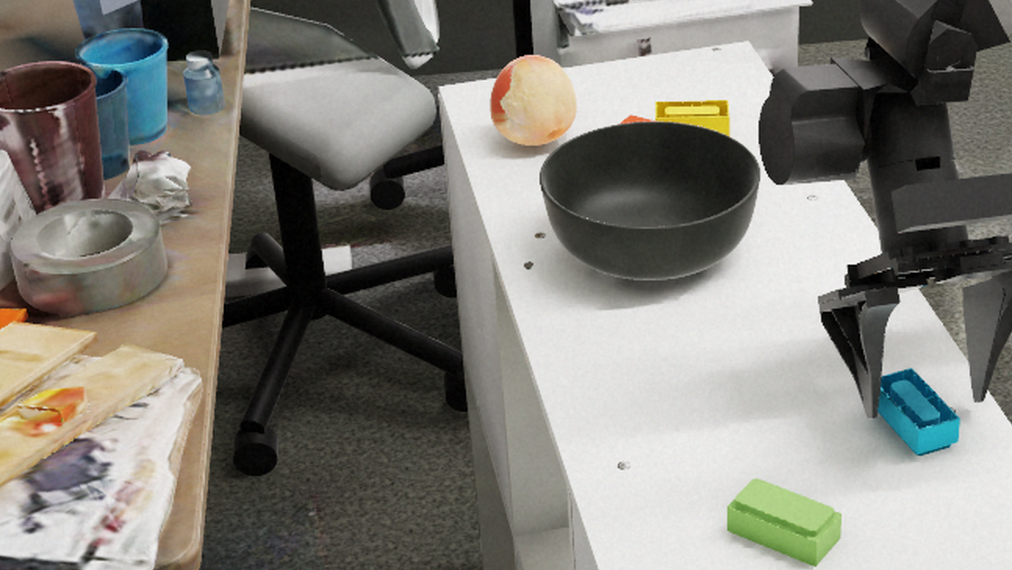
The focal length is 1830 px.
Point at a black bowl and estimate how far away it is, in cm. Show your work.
Location: (612, 218)
Edge pixels: (542, 200), (757, 200)
Size in pixels = 757 − 542 = 215 px
Actual size ≈ 15.8 cm
Distance = focal length × actual size ÷ size in pixels = 1830 × 15.8 ÷ 215 = 134.5 cm
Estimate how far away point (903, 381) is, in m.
1.224
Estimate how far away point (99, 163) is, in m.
1.561
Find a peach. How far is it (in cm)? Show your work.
Location: (535, 110)
Edge pixels: (533, 54), (533, 145)
Size in pixels = 145 − 54 = 91 px
Actual size ≈ 7.5 cm
Distance = focal length × actual size ÷ size in pixels = 1830 × 7.5 ÷ 91 = 150.8 cm
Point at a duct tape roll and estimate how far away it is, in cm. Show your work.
Location: (132, 268)
Edge pixels: (15, 274), (162, 238)
Size in pixels = √((162 − 15)² + (274 − 238)²) = 151 px
Actual size ≈ 11.6 cm
Distance = focal length × actual size ÷ size in pixels = 1830 × 11.6 ÷ 151 = 140.6 cm
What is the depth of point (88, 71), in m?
1.546
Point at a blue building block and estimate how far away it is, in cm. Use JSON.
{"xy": [906, 417], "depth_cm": 118.8}
